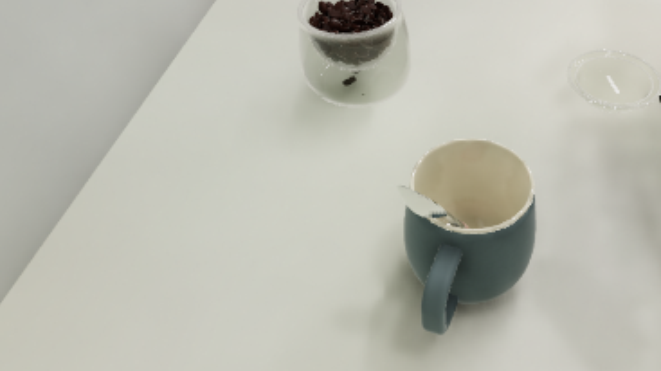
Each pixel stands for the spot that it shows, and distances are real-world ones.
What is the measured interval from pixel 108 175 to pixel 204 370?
0.207 metres

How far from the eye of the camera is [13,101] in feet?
1.516

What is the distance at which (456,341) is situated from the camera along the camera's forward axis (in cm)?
35.1

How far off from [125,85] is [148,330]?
0.266 m

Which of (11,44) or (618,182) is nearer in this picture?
(618,182)

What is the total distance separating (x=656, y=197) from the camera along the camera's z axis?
0.393 meters

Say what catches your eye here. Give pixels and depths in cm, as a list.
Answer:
- clear glass saucer (615, 81): 48.7 cm
- dark blue cup (494, 254): 31.1 cm

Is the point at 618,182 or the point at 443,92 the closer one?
the point at 618,182

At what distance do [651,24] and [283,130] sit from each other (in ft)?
1.387

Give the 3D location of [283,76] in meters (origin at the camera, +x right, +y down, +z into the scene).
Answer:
(-0.039, -0.109, 0.567)

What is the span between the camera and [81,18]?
1.696 ft

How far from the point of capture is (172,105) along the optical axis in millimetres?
560

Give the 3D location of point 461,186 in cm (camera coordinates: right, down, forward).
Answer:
(9.9, 0.1, 39.0)

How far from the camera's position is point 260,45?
608 mm

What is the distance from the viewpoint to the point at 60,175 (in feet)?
1.672

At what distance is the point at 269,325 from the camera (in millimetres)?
388

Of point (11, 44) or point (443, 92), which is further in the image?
point (443, 92)

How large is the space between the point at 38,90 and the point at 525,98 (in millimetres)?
399
